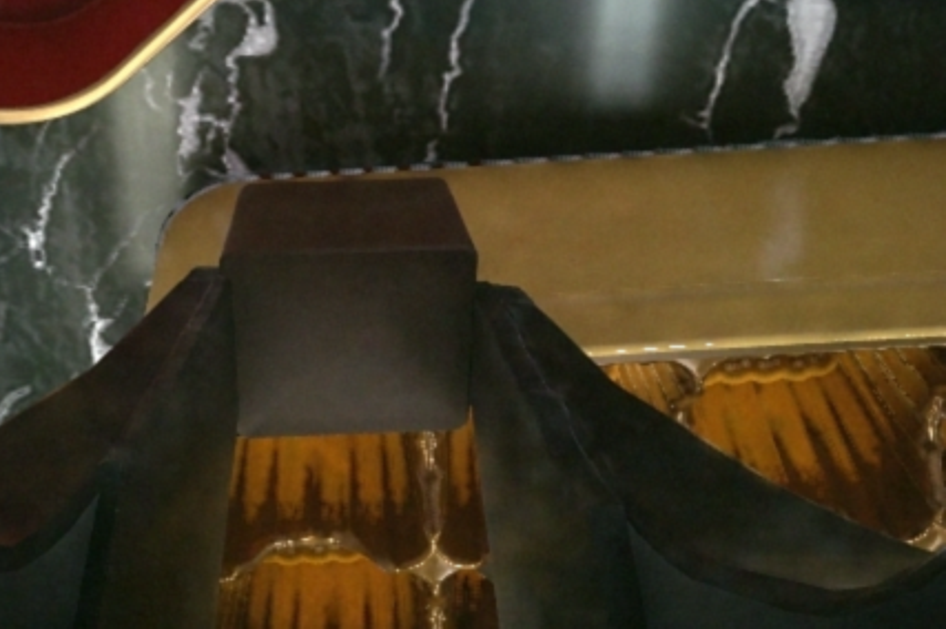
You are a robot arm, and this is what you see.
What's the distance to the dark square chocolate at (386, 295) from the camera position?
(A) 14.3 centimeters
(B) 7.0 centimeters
A
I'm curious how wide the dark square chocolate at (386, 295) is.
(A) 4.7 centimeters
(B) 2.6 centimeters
B
